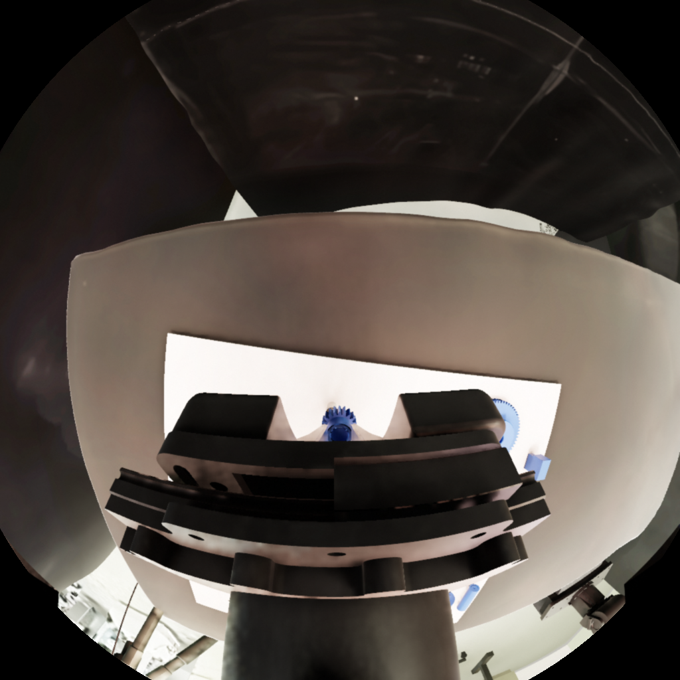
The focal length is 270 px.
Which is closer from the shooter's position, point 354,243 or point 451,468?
point 451,468

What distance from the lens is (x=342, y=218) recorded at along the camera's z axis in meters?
0.207

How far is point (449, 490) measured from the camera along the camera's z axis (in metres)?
0.032

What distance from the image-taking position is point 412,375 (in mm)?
205

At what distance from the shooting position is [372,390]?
20.5 centimetres

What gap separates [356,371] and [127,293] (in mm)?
235

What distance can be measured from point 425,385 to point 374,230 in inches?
5.21

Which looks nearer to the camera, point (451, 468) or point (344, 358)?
point (451, 468)

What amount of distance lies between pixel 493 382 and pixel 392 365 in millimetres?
94

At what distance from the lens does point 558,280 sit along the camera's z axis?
0.688 feet

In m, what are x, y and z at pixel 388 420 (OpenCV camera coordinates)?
(0.039, 0.065, 0.206)

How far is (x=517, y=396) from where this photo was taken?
20.6cm

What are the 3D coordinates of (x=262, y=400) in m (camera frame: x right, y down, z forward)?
(-0.014, 0.011, 0.048)

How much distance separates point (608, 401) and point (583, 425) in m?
0.061

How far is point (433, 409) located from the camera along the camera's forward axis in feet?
0.148

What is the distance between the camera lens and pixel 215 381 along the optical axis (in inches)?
8.05

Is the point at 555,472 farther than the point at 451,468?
Yes
